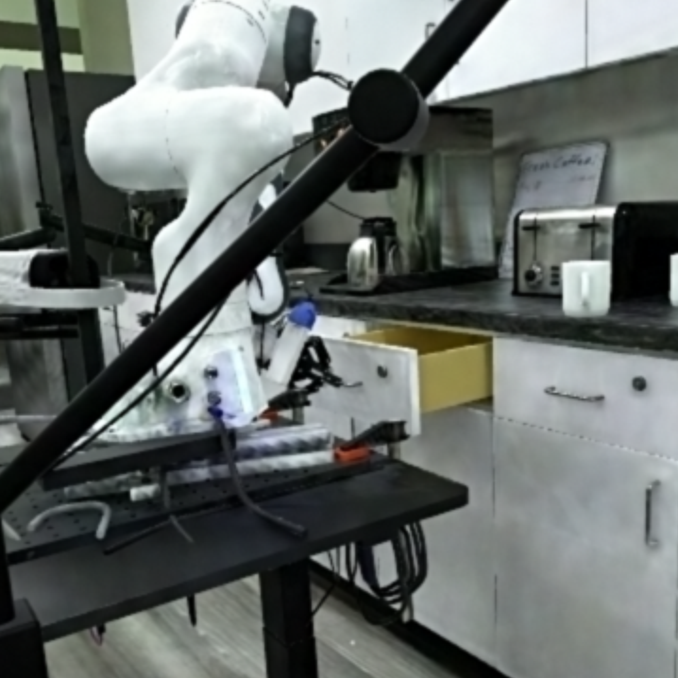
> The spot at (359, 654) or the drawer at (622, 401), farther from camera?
The spot at (359, 654) is further.
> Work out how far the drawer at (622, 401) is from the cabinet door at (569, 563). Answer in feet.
Just about 1.1 feet.
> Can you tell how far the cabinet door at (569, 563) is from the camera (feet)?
I'd estimate 4.5 feet.
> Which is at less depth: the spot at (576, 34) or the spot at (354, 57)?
The spot at (576, 34) is closer to the camera.
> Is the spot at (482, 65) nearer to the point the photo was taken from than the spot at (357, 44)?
yes
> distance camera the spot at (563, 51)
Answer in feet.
The depth is 5.1 feet.
